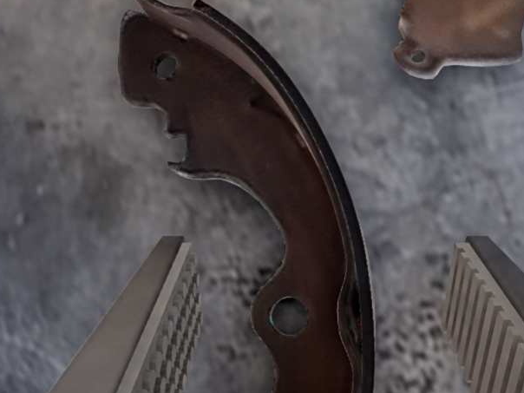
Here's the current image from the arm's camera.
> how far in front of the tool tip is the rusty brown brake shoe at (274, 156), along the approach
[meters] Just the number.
0.043
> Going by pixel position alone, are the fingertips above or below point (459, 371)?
Above.
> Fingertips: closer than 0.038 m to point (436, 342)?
No.
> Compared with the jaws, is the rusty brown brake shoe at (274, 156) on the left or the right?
left
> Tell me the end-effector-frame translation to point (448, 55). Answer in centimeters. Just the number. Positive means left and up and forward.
(-3.8, 4.3, 5.3)
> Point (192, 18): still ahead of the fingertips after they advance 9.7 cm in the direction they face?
No.
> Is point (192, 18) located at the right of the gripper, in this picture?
No.
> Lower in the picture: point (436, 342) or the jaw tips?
Point (436, 342).
